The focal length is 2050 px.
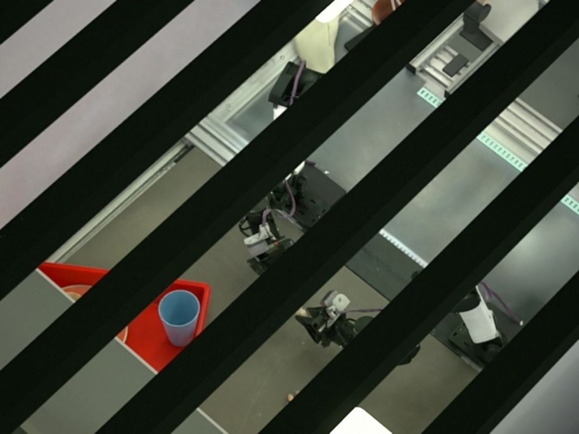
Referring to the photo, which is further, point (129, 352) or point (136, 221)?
point (136, 221)

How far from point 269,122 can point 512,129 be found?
1.897 feet

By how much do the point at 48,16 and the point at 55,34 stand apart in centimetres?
7.0

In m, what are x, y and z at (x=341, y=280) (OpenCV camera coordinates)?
(0.119, 0.145, 4.663)

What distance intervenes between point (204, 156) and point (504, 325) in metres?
0.821

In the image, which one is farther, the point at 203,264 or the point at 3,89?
the point at 203,264

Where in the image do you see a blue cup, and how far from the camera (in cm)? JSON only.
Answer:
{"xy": [182, 306], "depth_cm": 454.0}

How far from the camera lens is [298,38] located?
4952 millimetres

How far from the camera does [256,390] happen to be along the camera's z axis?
14.848ft

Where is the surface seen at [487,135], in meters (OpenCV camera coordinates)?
(0.468, -0.192, 4.848)

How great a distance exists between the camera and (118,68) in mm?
4421

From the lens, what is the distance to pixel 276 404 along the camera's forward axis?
177.50 inches

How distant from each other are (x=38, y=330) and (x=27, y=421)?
628 mm

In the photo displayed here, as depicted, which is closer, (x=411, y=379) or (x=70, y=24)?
(x=70, y=24)

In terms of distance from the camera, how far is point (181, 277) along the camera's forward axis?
15.317 ft

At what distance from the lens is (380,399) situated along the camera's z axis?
4.514 metres

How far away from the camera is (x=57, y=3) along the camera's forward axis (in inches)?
159.62

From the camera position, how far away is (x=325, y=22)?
496.3cm
